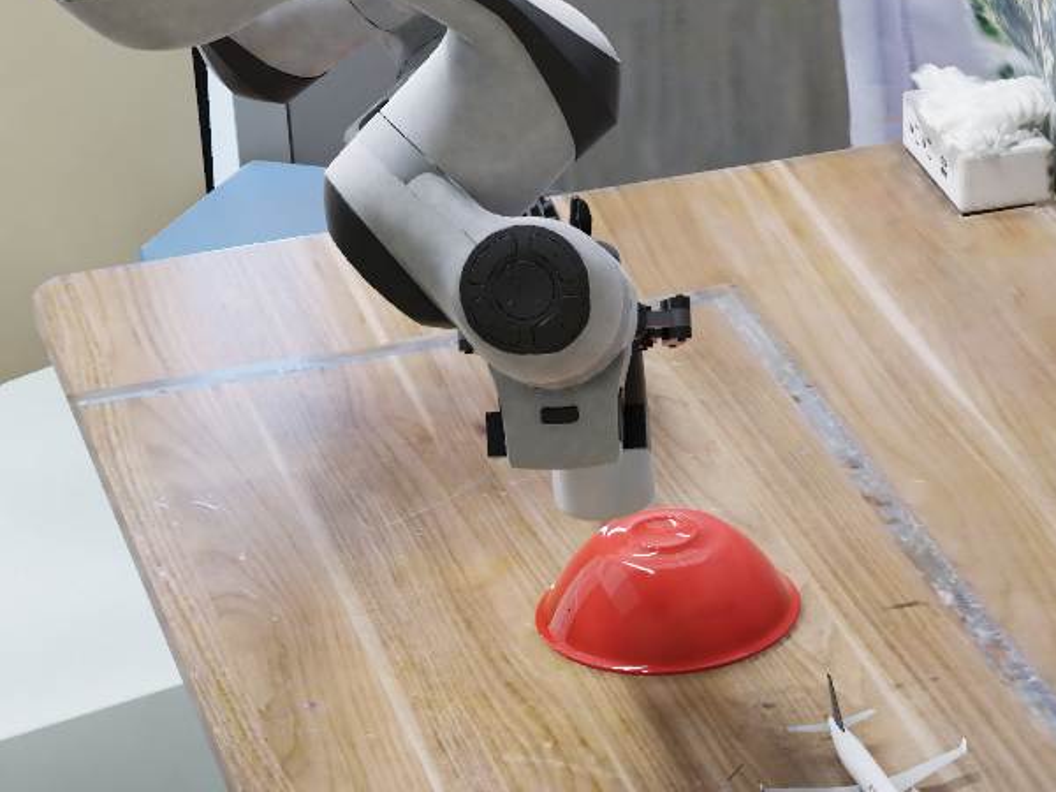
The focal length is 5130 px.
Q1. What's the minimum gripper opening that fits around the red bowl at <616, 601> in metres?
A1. Approx. 0.16 m

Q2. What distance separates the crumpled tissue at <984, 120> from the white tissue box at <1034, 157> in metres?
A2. Approx. 0.04 m

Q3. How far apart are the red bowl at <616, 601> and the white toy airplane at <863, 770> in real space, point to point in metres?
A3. Approx. 0.24 m

